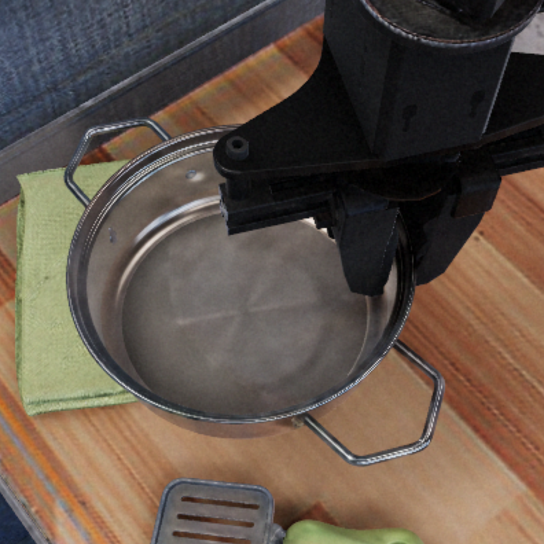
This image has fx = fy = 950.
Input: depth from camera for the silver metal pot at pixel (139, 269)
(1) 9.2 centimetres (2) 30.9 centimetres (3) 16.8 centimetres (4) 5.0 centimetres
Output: (2)
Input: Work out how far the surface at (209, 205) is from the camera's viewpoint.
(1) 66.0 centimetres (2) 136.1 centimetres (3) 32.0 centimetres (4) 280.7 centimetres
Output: (3)
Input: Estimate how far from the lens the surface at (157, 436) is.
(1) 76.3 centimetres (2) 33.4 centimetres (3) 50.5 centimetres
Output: (2)
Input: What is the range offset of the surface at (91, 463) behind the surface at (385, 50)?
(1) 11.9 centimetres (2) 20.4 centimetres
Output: (1)
